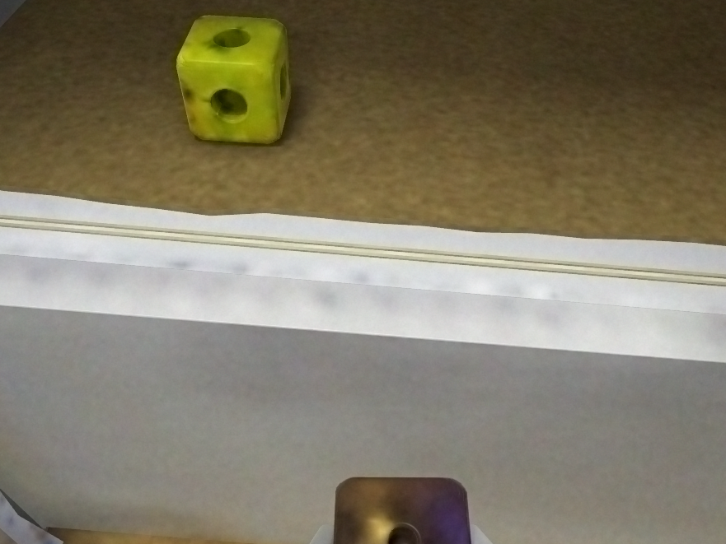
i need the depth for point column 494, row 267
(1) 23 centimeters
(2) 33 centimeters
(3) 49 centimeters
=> 1
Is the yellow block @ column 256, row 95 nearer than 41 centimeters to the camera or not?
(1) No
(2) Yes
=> 2
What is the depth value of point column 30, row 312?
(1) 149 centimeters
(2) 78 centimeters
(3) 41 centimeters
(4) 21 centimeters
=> 4
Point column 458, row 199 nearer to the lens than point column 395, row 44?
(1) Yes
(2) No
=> 1
